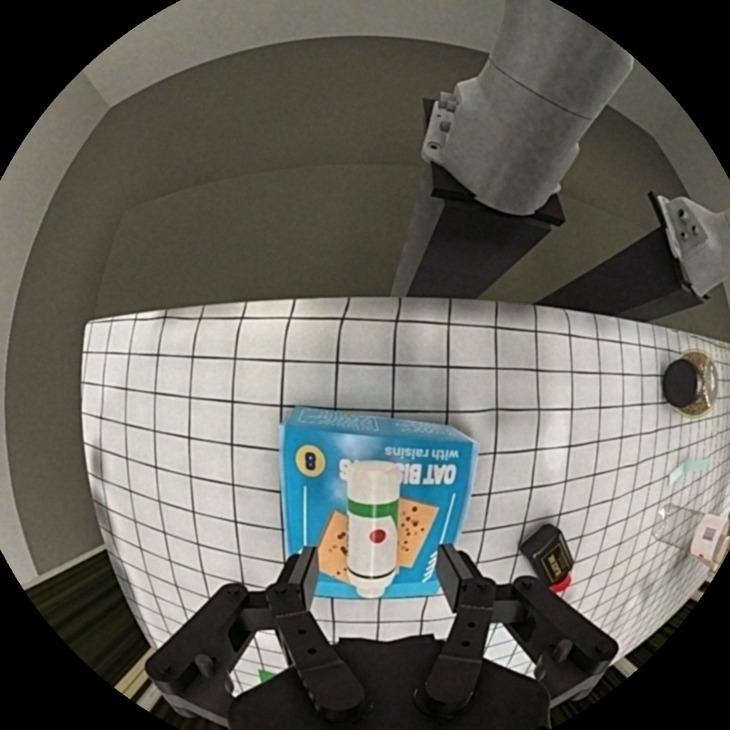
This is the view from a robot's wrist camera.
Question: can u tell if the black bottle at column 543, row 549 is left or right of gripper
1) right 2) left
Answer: 1

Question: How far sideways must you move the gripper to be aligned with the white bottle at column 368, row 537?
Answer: 5mm to the left

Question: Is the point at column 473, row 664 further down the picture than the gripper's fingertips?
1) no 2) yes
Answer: 2

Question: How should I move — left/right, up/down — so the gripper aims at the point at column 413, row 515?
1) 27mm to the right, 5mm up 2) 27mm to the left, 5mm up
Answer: 1

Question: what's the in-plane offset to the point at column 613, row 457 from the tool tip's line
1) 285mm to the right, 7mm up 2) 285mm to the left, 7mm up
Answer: 1

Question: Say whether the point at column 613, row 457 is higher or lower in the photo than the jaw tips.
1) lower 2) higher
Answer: 2

